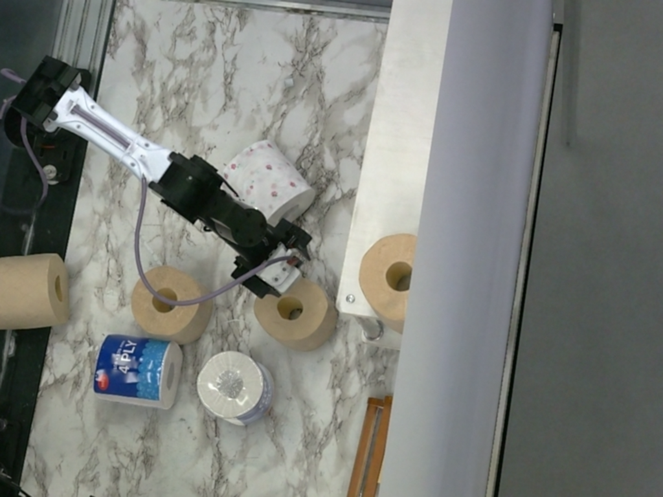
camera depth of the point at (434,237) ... 1.38 m
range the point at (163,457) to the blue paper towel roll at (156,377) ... 0.16 m
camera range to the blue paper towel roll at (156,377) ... 2.44 m
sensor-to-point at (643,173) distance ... 3.30 m
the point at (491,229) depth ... 1.91 m
